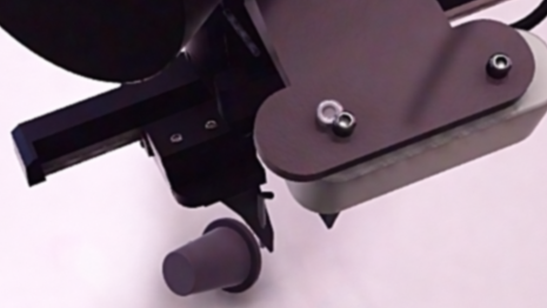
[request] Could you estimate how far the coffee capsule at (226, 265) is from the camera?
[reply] Approx. 48.9 centimeters
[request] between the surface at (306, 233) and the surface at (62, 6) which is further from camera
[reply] The surface at (306, 233)
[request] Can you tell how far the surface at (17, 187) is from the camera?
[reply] Approx. 54.8 centimeters
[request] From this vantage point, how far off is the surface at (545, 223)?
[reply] Approx. 54.3 centimeters
